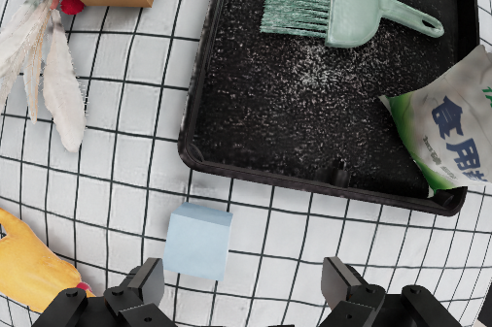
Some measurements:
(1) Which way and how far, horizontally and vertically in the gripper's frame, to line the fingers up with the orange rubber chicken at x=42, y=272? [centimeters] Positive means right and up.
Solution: [-19.0, -5.2]
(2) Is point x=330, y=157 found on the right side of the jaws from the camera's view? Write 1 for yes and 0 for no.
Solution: 1
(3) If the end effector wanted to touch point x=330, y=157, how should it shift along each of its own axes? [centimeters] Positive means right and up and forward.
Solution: [8.2, 5.6, 11.1]
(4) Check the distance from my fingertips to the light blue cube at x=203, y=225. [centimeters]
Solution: 7.3
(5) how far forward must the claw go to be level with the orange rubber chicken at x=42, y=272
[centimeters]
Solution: 7.0
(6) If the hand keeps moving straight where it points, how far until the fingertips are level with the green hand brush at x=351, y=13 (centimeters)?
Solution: 9.7
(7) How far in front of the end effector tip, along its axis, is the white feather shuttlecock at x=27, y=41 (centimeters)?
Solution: 6.1
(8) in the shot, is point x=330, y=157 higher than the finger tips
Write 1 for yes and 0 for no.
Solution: 1
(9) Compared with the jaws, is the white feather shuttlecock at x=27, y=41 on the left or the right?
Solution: left
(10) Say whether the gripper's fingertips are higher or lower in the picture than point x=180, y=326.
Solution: higher
